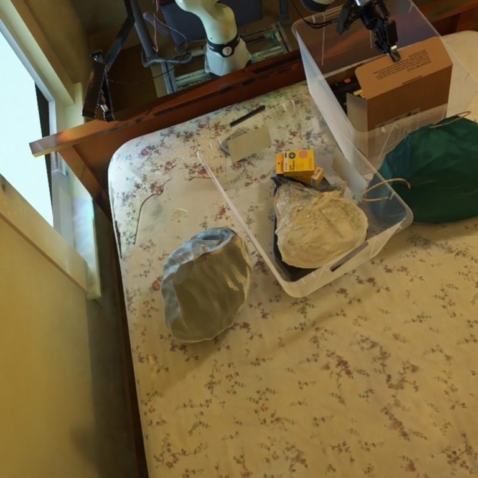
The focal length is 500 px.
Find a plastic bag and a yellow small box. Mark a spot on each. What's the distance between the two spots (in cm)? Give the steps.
Plastic bag: pixel (215, 259), depth ~ 113.0 cm
Yellow small box: pixel (293, 164), depth ~ 151.4 cm
Gap in the image plane ~ 35.1 cm
Depth gap = 151.4 - 113.0 = 38.4 cm
Total distance = sqrt(gap in the image plane**2 + depth gap**2) = sqrt(35.1**2 + 38.4**2) = 52.0 cm
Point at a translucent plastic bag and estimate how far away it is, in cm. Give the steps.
Position in the image: (335, 231)
Edges: (282, 257), (361, 210)
Span in pixels = sqrt((361 - 282)**2 + (257 - 210)**2) = 92 px
Physical span ~ 24.6 cm
Distance from the camera = focal length * physical span / span in pixels = 500 * 24.6 / 92 = 133.7 cm
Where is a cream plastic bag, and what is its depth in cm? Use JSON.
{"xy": [285, 203], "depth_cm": 144.3}
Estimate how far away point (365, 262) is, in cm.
147.3
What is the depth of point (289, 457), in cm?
124.3
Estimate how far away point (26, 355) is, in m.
1.322
